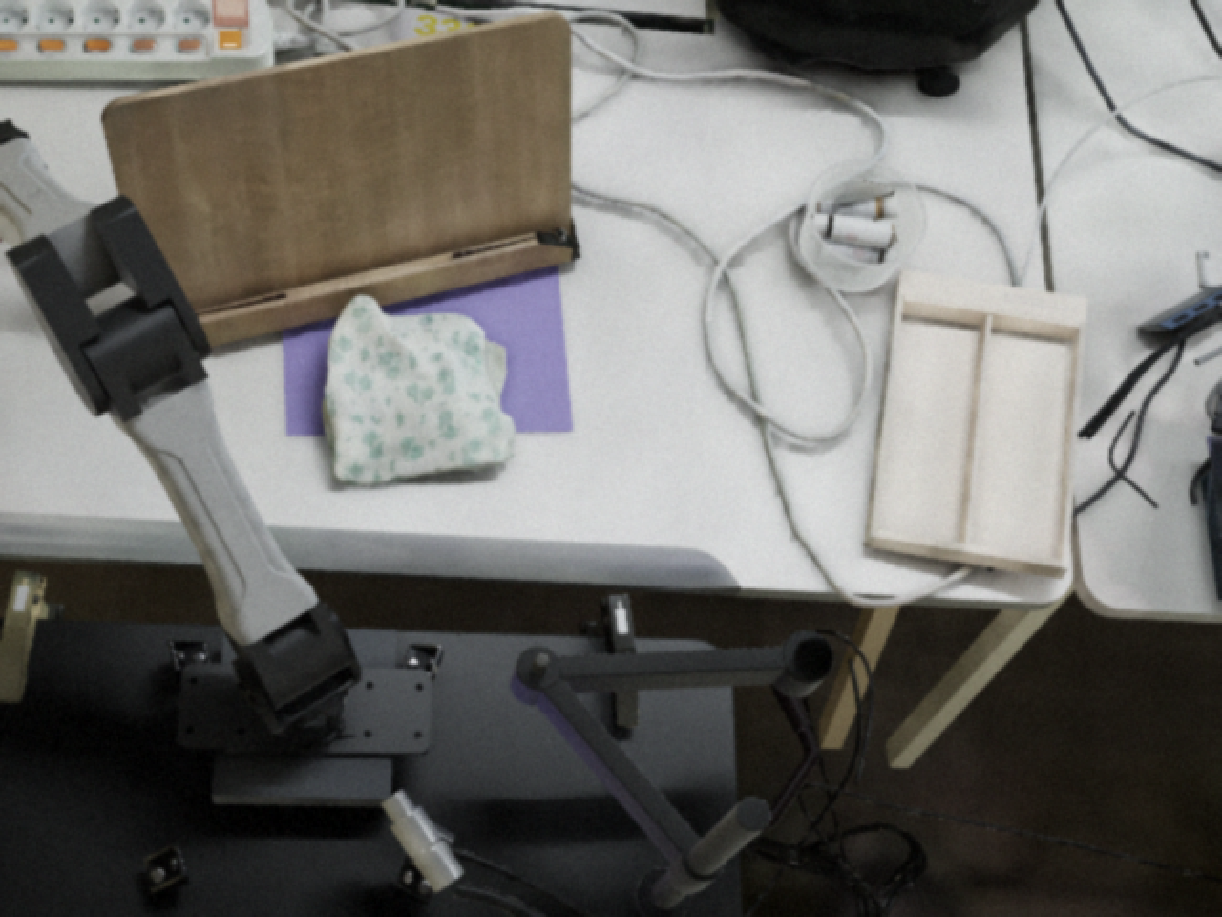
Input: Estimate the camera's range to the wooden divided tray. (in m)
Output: Around 1.69m
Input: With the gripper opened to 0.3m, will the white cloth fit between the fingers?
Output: Yes
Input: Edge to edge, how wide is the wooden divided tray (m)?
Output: Around 0.19m
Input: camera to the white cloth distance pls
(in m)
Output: Around 1.60m
